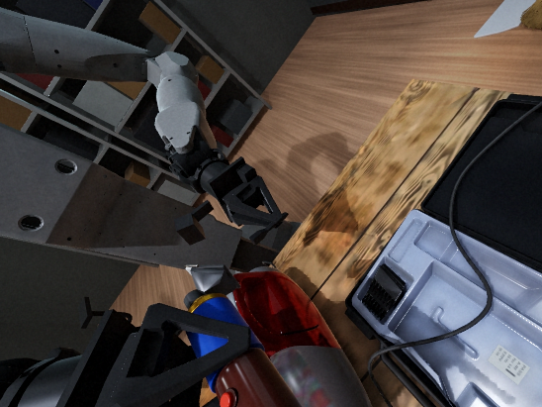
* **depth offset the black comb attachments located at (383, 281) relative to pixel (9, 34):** -19.4 centimeters
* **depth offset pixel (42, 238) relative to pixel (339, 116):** -120.9 centimeters
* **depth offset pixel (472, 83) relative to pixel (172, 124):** 62.8 centimeters
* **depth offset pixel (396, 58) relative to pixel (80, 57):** 93.7 centimeters
